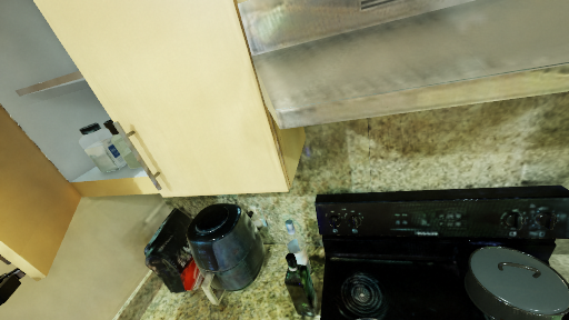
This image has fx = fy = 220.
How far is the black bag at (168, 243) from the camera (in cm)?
104.7
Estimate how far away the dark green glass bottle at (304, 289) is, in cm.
82.1
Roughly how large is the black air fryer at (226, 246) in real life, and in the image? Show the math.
Physical size ≈ 38.8 cm
Edge pixels: (214, 204), (240, 290)
Size in the image = √((240 - 214)² + (290 - 204)²) = 90 px
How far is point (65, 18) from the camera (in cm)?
44.3
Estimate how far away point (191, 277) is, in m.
1.05
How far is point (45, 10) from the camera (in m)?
0.44
